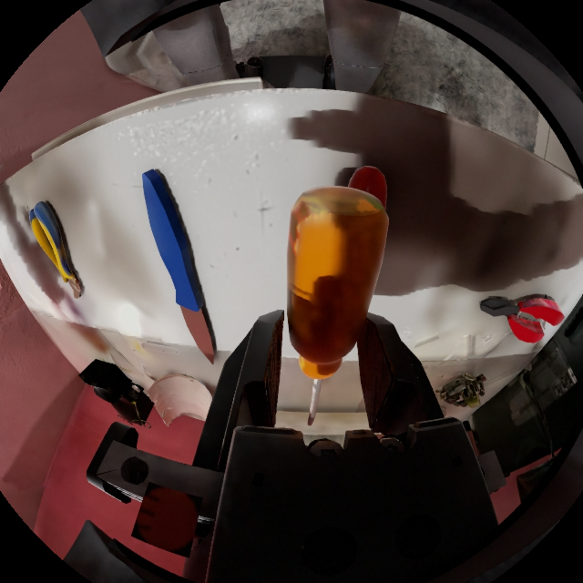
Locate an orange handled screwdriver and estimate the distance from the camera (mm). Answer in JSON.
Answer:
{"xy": [352, 231], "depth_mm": 53}

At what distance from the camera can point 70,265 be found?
0.18 meters

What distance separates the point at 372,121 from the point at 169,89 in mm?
1000

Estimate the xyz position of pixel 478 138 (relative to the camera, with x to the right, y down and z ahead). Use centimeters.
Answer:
(11.1, -9.1, 9.3)

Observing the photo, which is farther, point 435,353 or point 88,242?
point 435,353

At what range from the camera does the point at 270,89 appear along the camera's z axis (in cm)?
9.6

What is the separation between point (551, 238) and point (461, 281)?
0.344 ft

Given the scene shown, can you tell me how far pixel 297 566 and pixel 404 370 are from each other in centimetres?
5.4

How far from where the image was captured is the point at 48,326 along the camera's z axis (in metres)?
0.29

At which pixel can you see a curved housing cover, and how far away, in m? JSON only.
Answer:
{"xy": [197, 404], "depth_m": 0.347}

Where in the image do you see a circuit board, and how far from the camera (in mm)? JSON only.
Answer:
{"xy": [458, 384], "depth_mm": 254}

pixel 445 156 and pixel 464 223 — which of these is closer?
pixel 445 156

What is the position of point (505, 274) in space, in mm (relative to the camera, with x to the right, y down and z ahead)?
(180, -14, 149)

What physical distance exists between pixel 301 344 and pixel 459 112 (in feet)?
3.67

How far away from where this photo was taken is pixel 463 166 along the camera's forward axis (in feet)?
0.35

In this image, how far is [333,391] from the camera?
0.28m

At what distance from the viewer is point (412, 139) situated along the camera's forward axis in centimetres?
10.4

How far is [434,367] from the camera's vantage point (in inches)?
9.23

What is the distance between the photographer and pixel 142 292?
0.650 feet

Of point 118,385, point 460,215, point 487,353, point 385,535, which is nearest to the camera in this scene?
point 385,535

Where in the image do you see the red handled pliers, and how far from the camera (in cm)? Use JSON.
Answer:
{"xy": [504, 307], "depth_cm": 15.7}
